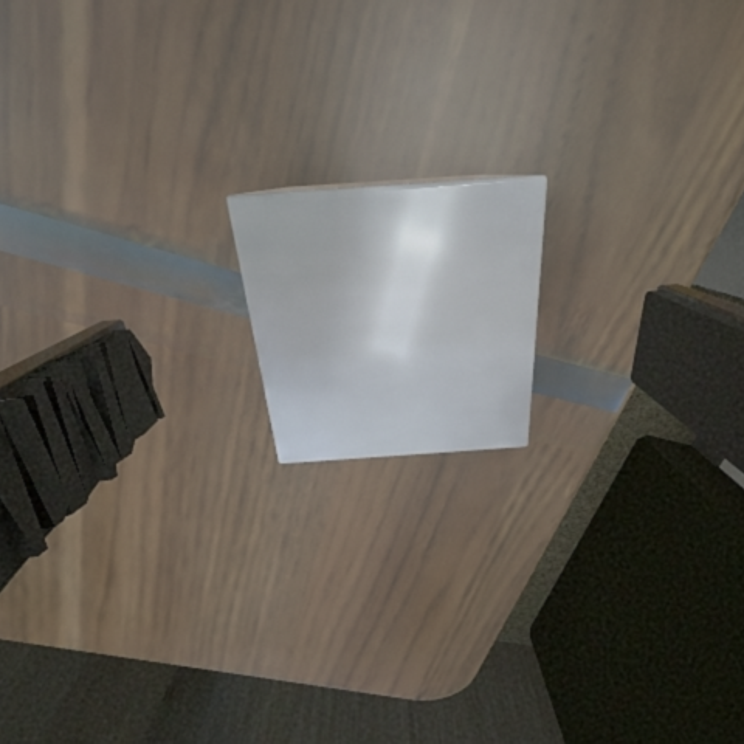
**For my lab report, what is the width of the white cube at pixel <394, 360>?**
0.064m

